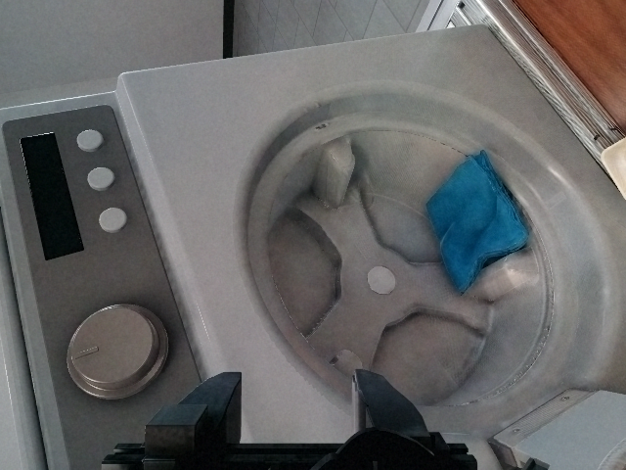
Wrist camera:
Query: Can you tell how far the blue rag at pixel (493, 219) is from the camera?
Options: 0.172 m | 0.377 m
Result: 0.377 m
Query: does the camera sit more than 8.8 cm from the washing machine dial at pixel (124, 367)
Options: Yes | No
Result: Yes
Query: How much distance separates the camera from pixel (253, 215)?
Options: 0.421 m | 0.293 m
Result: 0.293 m
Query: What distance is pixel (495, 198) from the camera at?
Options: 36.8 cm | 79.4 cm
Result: 36.8 cm
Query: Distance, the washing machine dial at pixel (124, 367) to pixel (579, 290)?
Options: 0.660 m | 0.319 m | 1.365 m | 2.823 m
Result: 0.319 m
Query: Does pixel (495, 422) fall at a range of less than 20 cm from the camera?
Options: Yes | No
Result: No
